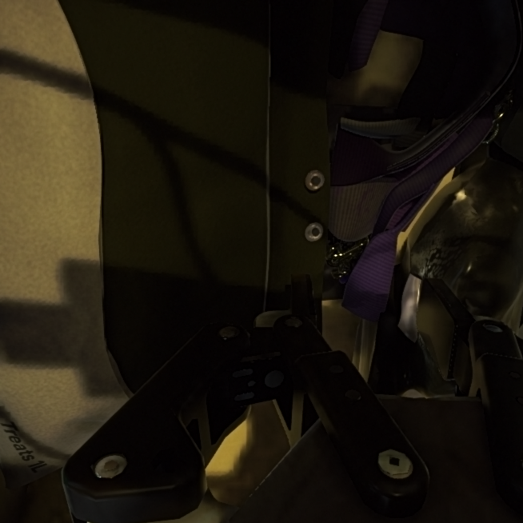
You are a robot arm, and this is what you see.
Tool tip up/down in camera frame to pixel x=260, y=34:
up
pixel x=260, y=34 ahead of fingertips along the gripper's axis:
0.3 inches
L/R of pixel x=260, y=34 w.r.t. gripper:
left
